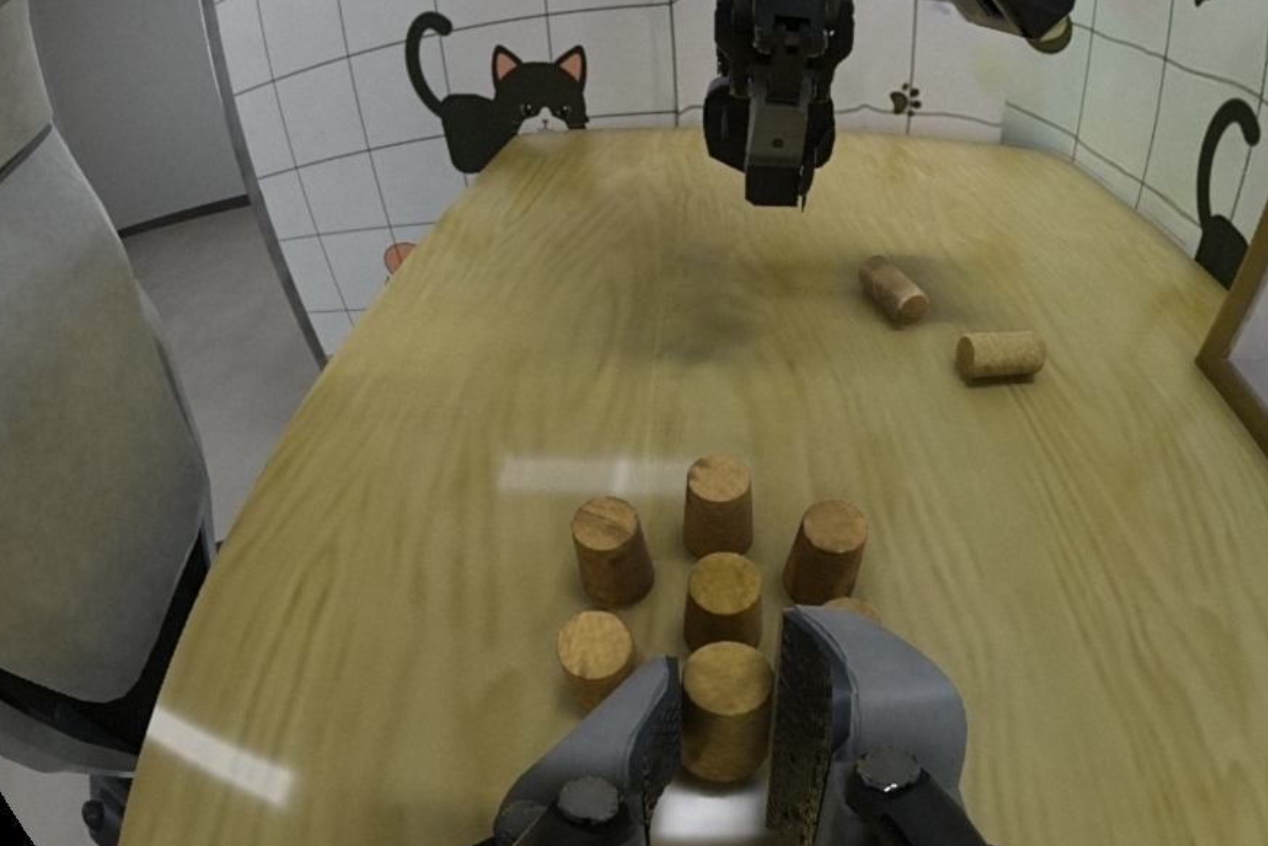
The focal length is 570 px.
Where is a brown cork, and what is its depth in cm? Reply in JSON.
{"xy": [613, 534], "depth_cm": 14.0}
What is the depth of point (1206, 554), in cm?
15.4
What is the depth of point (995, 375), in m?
0.23
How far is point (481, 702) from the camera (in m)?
0.13
